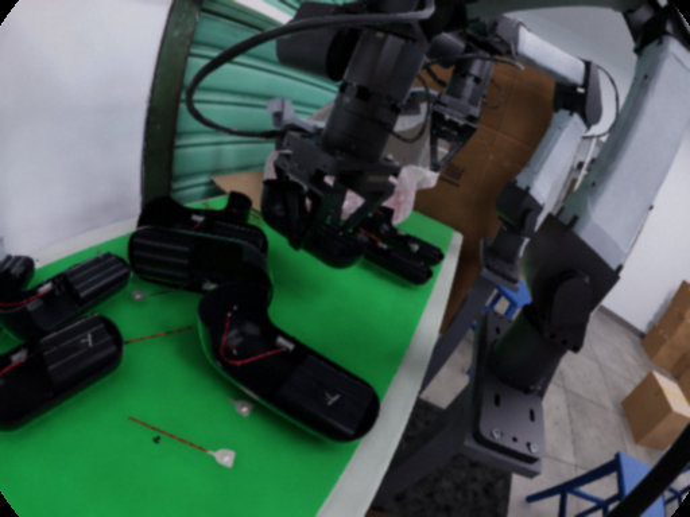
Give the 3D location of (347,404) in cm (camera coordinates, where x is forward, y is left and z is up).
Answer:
(16.2, -0.1, -9.1)

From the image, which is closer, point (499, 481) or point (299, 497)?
point (299, 497)

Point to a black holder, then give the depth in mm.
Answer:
[45,357], 100 mm

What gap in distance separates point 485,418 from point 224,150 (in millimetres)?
544

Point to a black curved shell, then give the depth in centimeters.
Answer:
[194, 263], 24.0 centimeters

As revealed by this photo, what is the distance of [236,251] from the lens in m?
0.248

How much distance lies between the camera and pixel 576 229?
15.5 centimetres

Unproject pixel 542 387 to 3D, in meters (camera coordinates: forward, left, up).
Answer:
(0.204, -0.184, -0.120)

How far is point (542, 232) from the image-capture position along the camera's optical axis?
8.00 inches

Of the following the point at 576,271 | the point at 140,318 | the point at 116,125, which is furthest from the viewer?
the point at 116,125

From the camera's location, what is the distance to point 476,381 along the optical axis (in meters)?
0.224

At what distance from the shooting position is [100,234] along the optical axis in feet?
0.844

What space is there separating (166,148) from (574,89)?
30.09 inches

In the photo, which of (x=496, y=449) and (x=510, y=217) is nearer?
(x=496, y=449)

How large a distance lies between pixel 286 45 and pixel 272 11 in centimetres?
26.6

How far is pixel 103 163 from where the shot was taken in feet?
0.858

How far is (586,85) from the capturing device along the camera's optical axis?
12.59 inches

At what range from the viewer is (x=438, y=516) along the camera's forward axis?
2.068 feet

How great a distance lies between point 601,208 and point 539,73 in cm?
57.5
